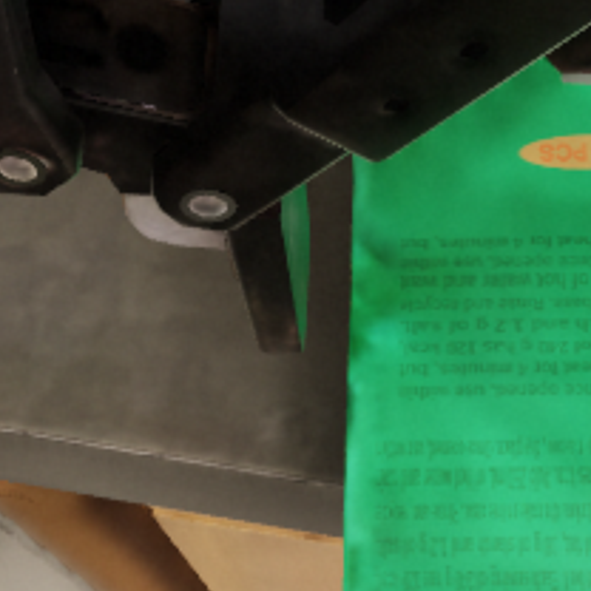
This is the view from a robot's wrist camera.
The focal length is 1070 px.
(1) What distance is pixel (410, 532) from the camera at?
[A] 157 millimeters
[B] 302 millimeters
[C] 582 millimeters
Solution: A
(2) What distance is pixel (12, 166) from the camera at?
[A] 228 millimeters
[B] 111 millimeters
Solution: B
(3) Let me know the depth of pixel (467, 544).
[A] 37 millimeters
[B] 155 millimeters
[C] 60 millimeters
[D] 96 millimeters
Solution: B
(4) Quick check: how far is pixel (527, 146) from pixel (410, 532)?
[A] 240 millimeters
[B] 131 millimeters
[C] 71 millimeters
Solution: C
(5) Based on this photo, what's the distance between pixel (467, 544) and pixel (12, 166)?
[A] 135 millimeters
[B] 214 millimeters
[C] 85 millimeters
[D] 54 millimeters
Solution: C
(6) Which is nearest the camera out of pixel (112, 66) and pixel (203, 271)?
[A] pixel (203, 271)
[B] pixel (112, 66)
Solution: B
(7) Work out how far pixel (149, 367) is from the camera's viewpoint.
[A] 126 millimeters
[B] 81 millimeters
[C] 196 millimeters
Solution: C
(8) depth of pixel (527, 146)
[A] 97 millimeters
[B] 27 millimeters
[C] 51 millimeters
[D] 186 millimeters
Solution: D
